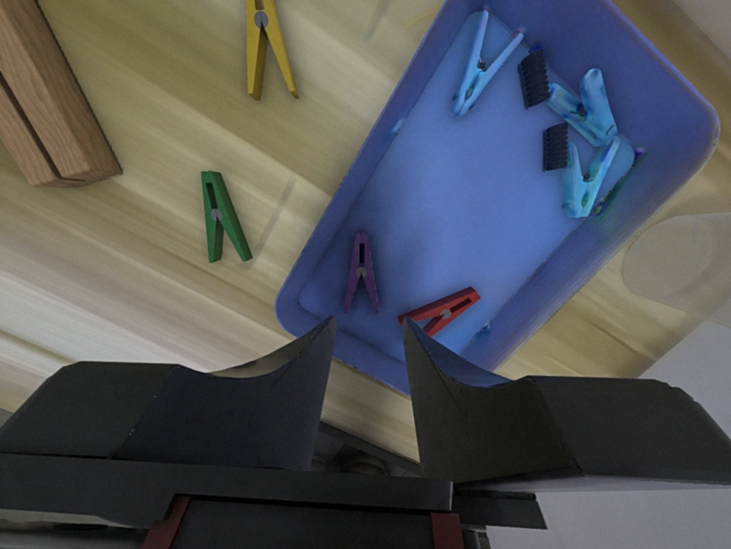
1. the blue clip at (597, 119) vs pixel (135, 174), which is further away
Pixel (135, 174), by depth.
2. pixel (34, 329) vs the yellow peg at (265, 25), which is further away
Pixel (34, 329), by depth.
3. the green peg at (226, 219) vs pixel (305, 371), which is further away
The green peg at (226, 219), by depth.
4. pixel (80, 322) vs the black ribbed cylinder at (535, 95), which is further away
Pixel (80, 322), by depth.
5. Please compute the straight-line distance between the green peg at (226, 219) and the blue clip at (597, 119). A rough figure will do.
27 cm or so.
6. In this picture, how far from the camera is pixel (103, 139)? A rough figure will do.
Around 17 cm.
